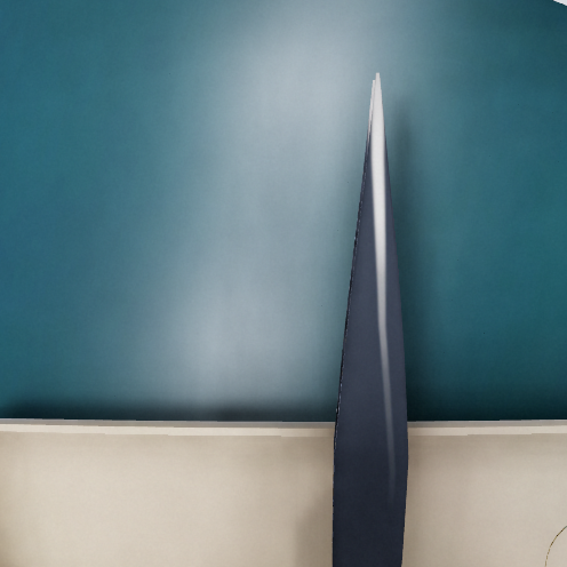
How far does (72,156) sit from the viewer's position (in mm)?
88

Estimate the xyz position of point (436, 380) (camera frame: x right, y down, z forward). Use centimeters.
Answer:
(2.4, 1.5, 8.9)

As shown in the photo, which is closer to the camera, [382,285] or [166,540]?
[382,285]

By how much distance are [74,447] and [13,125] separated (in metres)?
0.054

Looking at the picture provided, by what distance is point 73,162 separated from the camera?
88 mm

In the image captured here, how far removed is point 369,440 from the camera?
0.073 metres

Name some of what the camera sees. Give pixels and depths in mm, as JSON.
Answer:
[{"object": "black tweezers", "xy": [372, 396], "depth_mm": 72}]

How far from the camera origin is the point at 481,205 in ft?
0.278

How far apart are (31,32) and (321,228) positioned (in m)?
0.057

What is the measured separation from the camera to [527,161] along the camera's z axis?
0.083 m

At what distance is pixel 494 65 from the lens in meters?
0.081

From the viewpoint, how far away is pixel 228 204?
8.7cm

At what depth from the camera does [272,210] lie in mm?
87

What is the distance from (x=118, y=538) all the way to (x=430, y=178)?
7.9 cm

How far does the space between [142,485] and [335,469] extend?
0.037 meters

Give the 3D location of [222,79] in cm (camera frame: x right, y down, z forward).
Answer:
(-0.9, -3.0, 8.5)
